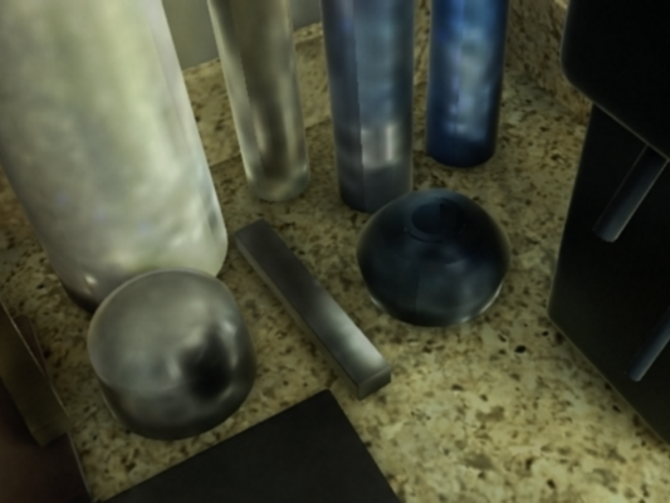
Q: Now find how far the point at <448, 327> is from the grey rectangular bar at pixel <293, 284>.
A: 127mm.
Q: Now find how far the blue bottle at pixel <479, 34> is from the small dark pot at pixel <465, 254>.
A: 185mm.
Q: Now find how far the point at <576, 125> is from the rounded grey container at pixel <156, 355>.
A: 472mm.
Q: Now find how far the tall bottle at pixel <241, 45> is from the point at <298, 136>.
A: 110mm.
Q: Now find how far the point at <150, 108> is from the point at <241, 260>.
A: 191mm.
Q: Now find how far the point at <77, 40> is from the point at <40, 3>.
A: 30mm.
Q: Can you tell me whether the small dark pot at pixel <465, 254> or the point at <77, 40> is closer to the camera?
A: The point at <77, 40>.
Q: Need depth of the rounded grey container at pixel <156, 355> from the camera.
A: 514mm.
